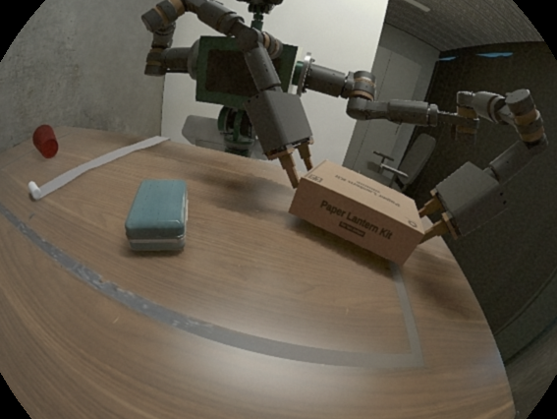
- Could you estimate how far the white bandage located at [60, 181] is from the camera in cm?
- It's 29.2 cm away.
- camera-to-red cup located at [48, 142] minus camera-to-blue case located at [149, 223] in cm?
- 11.4 cm behind.
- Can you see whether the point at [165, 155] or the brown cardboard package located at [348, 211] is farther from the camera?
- That would be the point at [165, 155].
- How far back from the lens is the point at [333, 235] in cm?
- 36.1 cm from the camera.
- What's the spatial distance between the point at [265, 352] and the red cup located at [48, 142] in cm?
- Looks like 69.5 cm.
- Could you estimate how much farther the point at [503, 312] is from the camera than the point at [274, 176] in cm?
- Looks like 25.5 cm.
